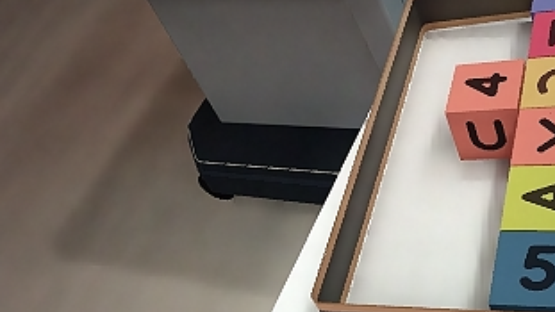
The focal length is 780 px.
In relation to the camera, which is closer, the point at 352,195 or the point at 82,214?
the point at 352,195

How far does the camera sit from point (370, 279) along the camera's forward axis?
52.1 cm

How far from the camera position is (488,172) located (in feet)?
1.79

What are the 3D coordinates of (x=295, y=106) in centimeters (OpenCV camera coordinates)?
(3.7, -10.1, 158.9)

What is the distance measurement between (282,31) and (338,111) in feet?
0.69

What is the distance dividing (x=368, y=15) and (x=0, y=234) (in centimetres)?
121.5

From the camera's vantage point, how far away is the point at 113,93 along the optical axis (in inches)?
89.84

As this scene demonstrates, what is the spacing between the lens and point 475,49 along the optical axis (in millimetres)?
641

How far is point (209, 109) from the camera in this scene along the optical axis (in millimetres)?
1807

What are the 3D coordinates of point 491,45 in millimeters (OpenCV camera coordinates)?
(176, -91, 637)

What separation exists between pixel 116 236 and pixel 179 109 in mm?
420

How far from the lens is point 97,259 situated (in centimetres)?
180.8

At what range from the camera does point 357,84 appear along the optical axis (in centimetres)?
145.7

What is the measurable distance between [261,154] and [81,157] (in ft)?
2.28

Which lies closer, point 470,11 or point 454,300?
point 454,300

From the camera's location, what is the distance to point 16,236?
1986mm

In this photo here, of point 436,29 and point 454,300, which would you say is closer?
point 454,300
